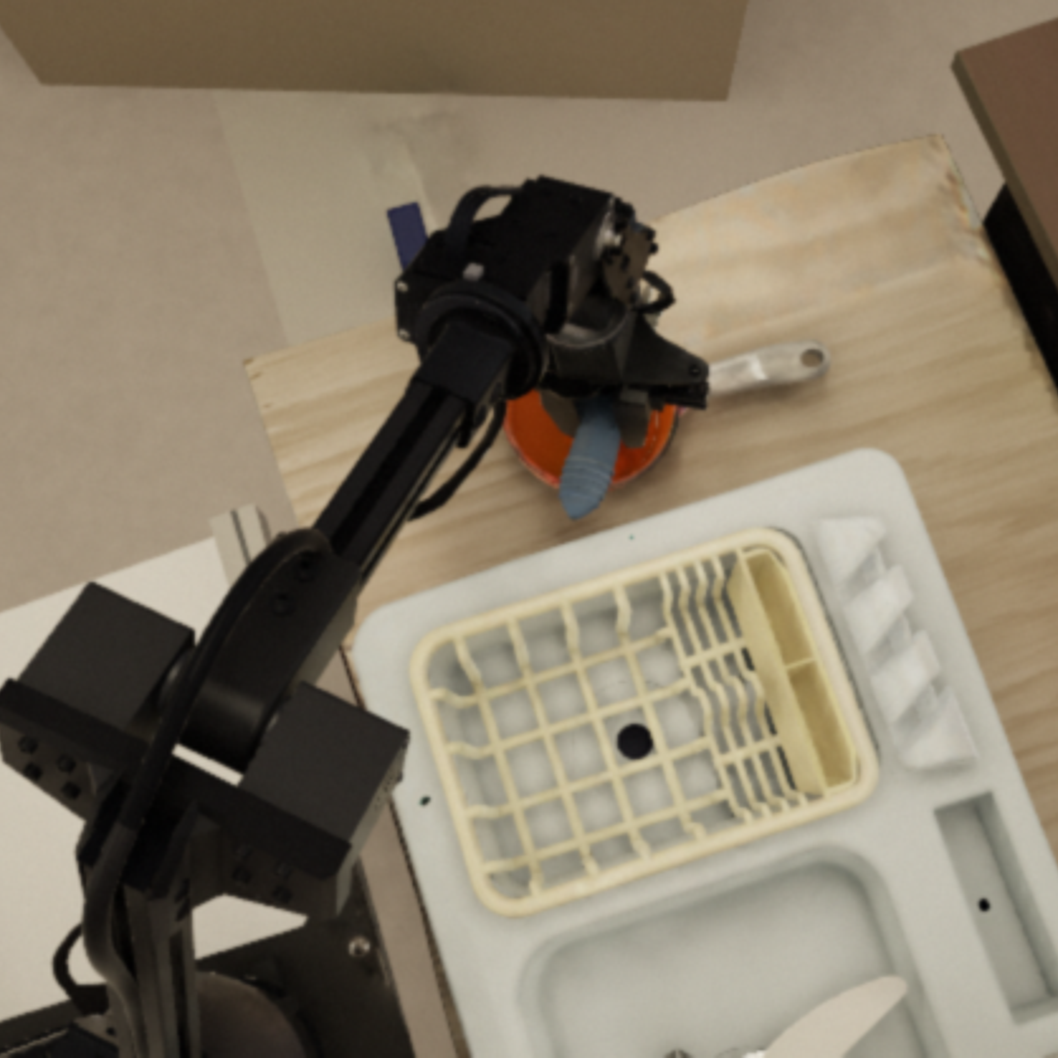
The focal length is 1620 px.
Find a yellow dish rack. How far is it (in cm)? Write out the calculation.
Pixel: (808, 649)
Edges: (443, 785), (837, 653)
Span in pixels = sqrt((837 - 443)^2 + (785 - 653)^2) = 416 px
True span: about 18.6 cm
Distance = focal length * true span / span in pixels = 1620 * 18.6 / 416 = 72.4 cm
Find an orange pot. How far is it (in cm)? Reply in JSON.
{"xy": [750, 370], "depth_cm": 82.4}
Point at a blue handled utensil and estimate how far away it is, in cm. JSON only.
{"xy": [585, 482], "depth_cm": 74.0}
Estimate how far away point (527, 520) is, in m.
0.846
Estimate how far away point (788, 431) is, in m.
0.848
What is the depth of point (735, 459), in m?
0.846
